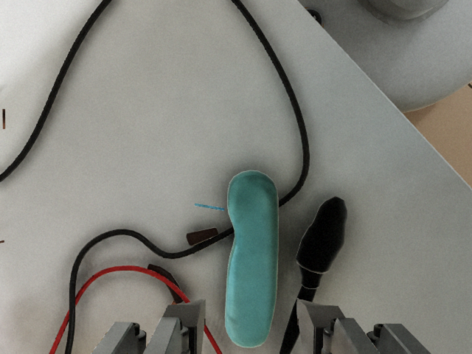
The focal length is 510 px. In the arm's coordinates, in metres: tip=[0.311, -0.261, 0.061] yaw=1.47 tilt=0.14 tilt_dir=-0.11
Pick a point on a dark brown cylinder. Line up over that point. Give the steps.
Dark brown cylinder: pixel (206, 235)
Spot straight below the gripper: (248, 273)
Gap right in the picture ≈ -0.023 m
Gap up in the picture ≈ 0.015 m
Picture right, in the arm's axes = (cos(yaw), sin(yaw)) = (cos(1.47), sin(1.47)) = (0.101, 0.995)
Picture up, in the arm's axes = (-sin(yaw), cos(yaw)) = (-0.995, 0.101)
Move = gap right · picture right + gap up · picture up = -0.023 · (0.101, 0.995) + 0.015 · (-0.995, 0.101) = (-0.017, -0.021) m
Target = tip + move = (0.311, -0.261) + (-0.017, -0.021) = (0.294, -0.282) m
Length of the move = √((-0.017)² + (-0.021)²) = 0.027 m
Lined up already (within 0.02 m)? 0.027 ≥ 0.02, so no
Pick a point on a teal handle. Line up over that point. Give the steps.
Teal handle: pixel (244, 213)
Spot straight below the gripper: (248, 273)
Gap right in the picture ≈ -0.003 m
Gap up in the picture ≈ 0.032 m
Picture right, in the arm's axes = (cos(yaw), sin(yaw)) = (cos(1.47), sin(1.47)) = (0.101, 0.995)
Picture up, in the arm's axes = (-sin(yaw), cos(yaw)) = (-0.995, 0.101)
Move = gap right · picture right + gap up · picture up = -0.003 · (0.101, 0.995) + 0.032 · (-0.995, 0.101) = (-0.032, 0.000) m
Target = tip + move = (0.311, -0.261) + (-0.032, 0.000) = (0.279, -0.261) m
Length of the move = √((-0.032)² + 0.000²) = 0.032 m
Lined up already (within 0.02 m)? 0.032 ≥ 0.02, so no
